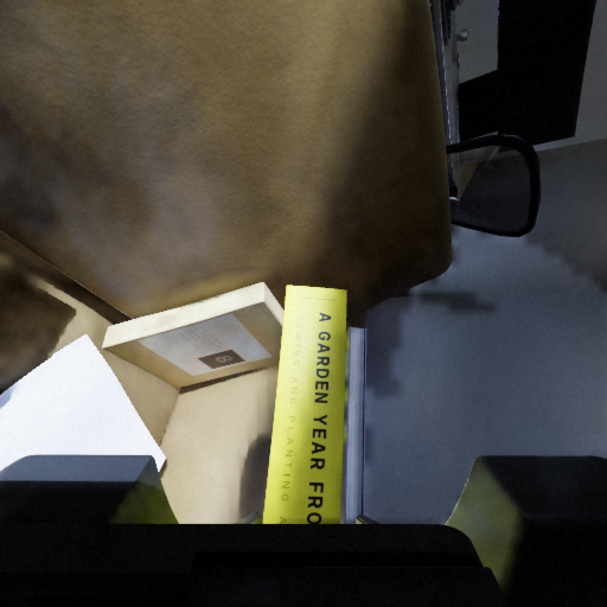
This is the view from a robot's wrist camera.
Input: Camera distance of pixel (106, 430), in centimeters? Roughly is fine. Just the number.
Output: 41
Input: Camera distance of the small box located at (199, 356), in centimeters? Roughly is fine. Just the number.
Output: 49
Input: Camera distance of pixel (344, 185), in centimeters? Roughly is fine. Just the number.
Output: 33
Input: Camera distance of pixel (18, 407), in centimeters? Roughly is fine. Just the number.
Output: 32
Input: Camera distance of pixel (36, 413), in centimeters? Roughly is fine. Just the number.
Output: 33
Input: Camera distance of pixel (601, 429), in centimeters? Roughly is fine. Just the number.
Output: 132
